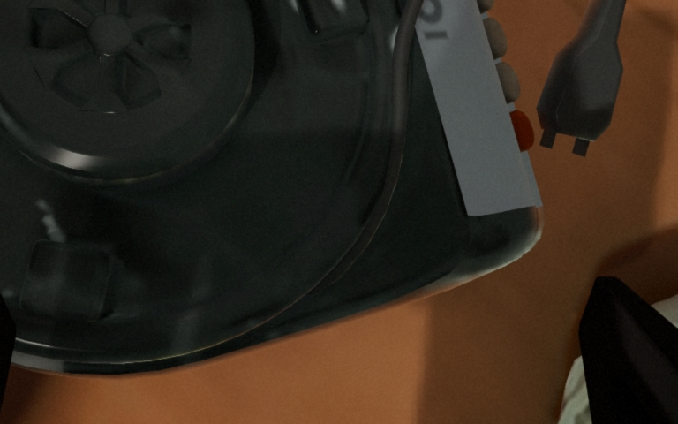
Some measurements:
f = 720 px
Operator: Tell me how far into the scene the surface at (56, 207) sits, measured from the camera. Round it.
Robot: It's 0.15m away.
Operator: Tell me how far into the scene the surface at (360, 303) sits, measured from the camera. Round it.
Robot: It's 0.17m away.
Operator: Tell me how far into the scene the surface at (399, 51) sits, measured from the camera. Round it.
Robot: It's 0.16m away.
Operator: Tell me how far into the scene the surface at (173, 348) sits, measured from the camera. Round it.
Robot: It's 0.15m away.
